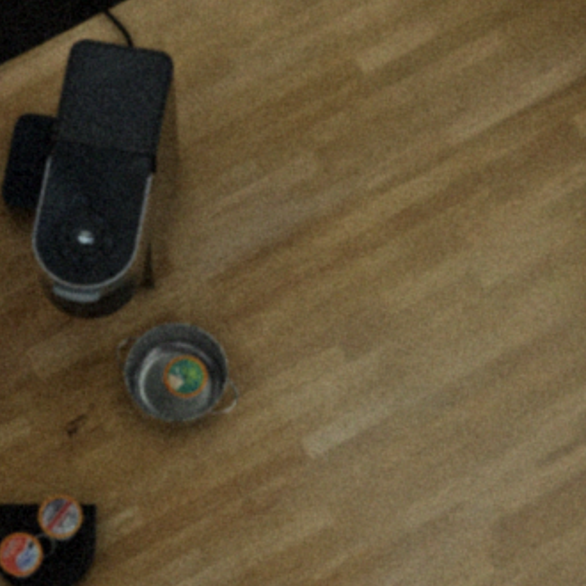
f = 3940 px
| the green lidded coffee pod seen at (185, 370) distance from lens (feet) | 15.1 |
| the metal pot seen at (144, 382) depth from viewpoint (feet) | 15.3 |
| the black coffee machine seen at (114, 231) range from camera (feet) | 14.4 |
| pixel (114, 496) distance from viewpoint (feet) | 15.1 |
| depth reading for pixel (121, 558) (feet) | 15.1 |
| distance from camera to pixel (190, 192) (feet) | 15.5 |
